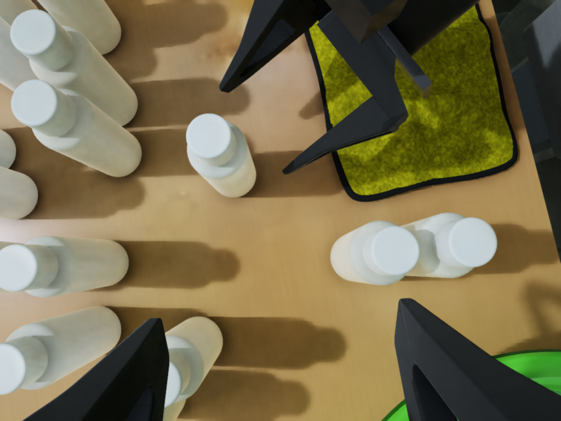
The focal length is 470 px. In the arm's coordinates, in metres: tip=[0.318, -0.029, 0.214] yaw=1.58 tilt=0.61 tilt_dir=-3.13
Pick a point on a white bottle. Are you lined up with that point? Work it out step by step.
White bottle: pixel (81, 121)
Going straight down, the gripper lands at: (282, 275)
Error right in the image ≈ -0.114 m
Error up in the image ≈ 0.099 m
Image right, in the arm's axes = (cos(yaw), sin(yaw)) = (cos(1.58), sin(1.58)) = (-0.009, 1.000)
Image up, in the arm's axes = (-sin(yaw), cos(yaw)) = (-1.000, -0.009)
Move = error right × image right + error up × image up = -0.114 × (-0.009, 1.000) + 0.099 × (-1.000, -0.009) = (-0.098, -0.115) m
New position = tip + move = (0.318, -0.029) + (-0.098, -0.115) = (0.220, -0.144) m
Distance to move = √((-0.098)² + (-0.115)²) = 0.151 m
Lined up (within 0.02 m)? 0.151 ≥ 0.02, so no
